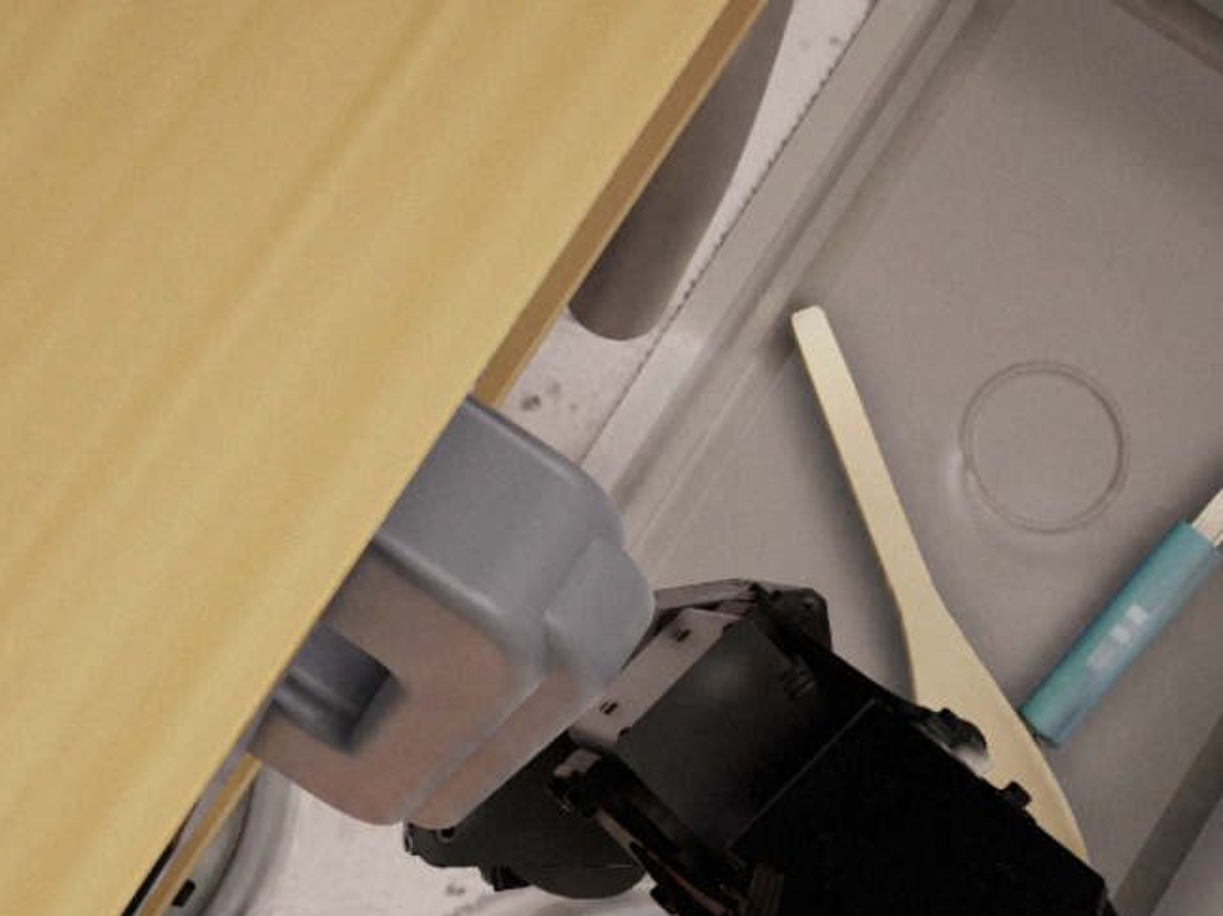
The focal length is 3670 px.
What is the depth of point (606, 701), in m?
0.57
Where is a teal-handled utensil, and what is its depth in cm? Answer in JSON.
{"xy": [1152, 598], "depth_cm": 83.4}
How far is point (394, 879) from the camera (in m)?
0.75
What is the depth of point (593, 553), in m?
0.34
